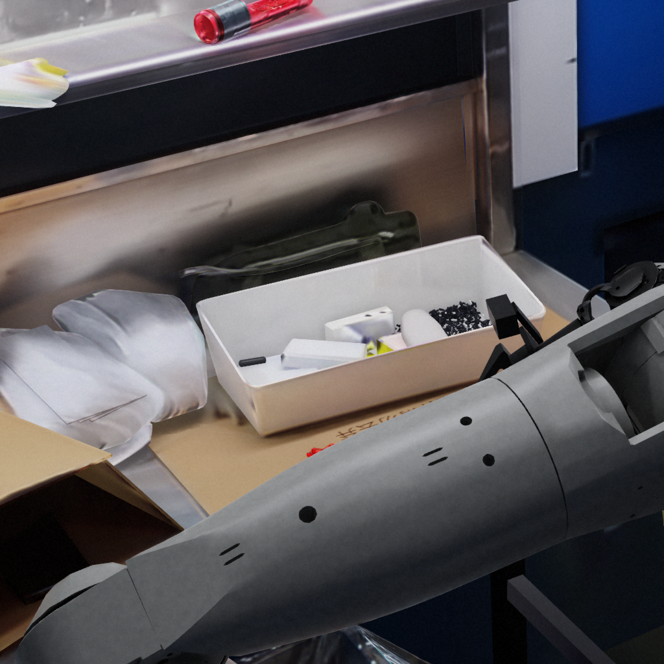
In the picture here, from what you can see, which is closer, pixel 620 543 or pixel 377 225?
pixel 377 225

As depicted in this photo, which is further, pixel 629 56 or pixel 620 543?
pixel 620 543

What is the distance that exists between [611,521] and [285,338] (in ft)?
3.416

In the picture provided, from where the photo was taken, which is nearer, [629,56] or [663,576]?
[629,56]

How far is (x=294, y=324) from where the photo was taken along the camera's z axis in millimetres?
2101

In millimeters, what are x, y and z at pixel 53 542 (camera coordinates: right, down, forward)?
(-288, 218, 1783)

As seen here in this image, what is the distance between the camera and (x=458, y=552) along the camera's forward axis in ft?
3.418

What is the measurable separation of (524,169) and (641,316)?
128.0cm

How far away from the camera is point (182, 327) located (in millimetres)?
2050

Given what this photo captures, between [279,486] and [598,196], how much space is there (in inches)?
61.11

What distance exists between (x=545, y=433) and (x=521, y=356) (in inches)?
28.60

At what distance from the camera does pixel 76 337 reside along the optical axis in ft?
6.658

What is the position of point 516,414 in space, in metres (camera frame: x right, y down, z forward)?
(0.113, 0.050, 1.058)

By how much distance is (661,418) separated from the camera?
3.577ft

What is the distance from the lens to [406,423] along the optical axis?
106.8 centimetres

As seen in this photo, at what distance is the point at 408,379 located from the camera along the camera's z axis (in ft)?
6.527

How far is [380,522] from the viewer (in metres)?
1.026
